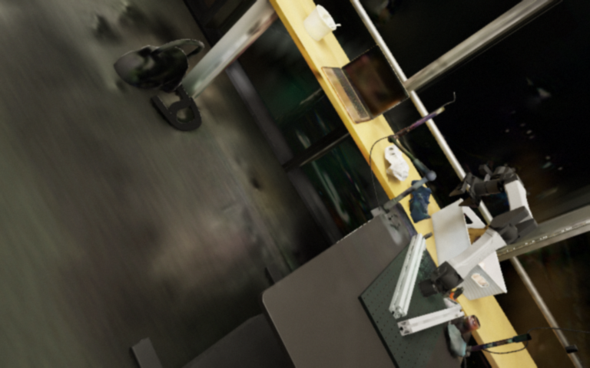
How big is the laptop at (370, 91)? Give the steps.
Physical span ≈ 29.9 cm
Edges: (352, 60), (383, 112)
Apparent span = √((383 - 352)² + (112 - 60)²) = 61 px
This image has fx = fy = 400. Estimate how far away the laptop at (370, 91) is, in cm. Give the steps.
Depth = focal length · physical span / apparent span = 400 · 29.9 / 61 = 196.1 cm
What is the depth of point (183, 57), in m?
2.04
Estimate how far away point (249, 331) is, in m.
1.62
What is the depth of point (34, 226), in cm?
133.4
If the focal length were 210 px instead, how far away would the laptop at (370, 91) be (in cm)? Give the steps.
Depth = focal length · physical span / apparent span = 210 · 29.9 / 61 = 102.9 cm
